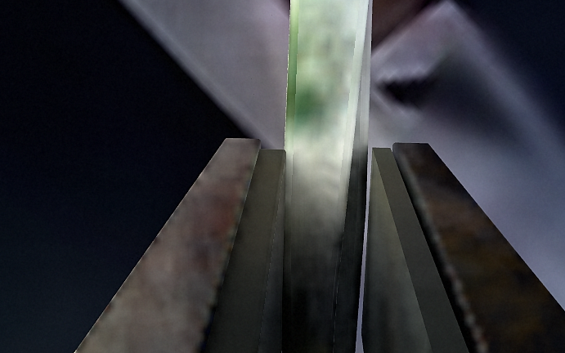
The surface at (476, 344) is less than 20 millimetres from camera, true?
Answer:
no
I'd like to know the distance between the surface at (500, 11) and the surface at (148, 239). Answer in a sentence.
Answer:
The surface at (500, 11) and the surface at (148, 239) are 113 millimetres apart.
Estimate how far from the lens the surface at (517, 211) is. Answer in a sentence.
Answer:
The surface at (517, 211) sits 167 millimetres from the camera.
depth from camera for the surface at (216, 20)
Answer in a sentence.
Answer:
The surface at (216, 20) appears at a camera distance of 173 millimetres.
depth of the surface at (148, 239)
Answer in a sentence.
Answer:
The distance between the lens and the surface at (148, 239) is 171 millimetres.
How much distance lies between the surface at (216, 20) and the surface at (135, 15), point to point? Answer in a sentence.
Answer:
The vector from the surface at (216, 20) to the surface at (135, 15) has a length of 22 millimetres.
